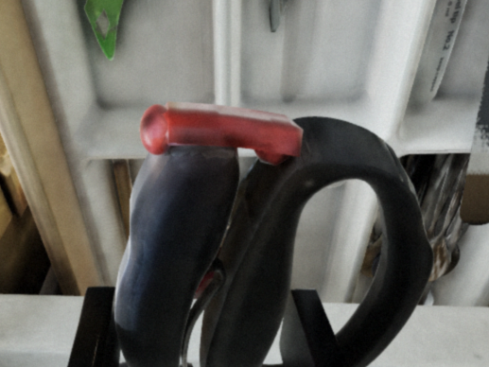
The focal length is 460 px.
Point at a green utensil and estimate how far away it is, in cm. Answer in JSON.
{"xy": [98, 4], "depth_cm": 26.0}
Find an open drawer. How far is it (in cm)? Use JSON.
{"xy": [33, 135], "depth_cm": 24.3}
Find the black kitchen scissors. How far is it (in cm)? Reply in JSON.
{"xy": [167, 189], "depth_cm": 7.4}
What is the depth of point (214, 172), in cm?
7.1
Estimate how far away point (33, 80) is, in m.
0.242
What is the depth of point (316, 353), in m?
0.098
